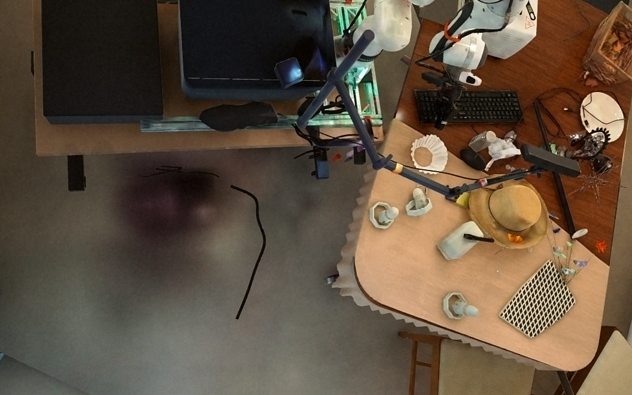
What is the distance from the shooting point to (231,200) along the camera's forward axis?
7.669ft

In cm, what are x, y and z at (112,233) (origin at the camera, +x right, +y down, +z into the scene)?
(-91.5, 16.0, 216.7)

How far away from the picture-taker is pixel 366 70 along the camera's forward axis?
1712mm

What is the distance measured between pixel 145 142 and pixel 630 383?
2.33m

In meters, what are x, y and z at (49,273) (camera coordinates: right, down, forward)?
(-1.146, 0.328, 2.069)

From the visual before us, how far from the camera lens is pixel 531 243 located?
1759mm

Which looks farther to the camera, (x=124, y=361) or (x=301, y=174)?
(x=301, y=174)

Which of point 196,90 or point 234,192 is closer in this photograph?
point 196,90

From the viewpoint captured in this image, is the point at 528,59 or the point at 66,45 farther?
the point at 528,59

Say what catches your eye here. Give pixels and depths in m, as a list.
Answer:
- black rod (565, 209): 1.878 m
- crumpled white paper (510, 150): 1.840 m
- pale rounded box (463, 236): 1.654 m
- wooden box (595, 64): 2.025 m

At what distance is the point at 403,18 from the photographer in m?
1.39

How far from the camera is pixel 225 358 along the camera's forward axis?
219.5 centimetres

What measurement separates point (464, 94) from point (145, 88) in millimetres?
1166

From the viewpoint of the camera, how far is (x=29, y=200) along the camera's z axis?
2.10 meters

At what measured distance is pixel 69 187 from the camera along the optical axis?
202.5 centimetres

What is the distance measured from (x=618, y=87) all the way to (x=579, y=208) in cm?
61.7

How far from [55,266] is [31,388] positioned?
19.73 inches

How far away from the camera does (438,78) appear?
63.99 inches
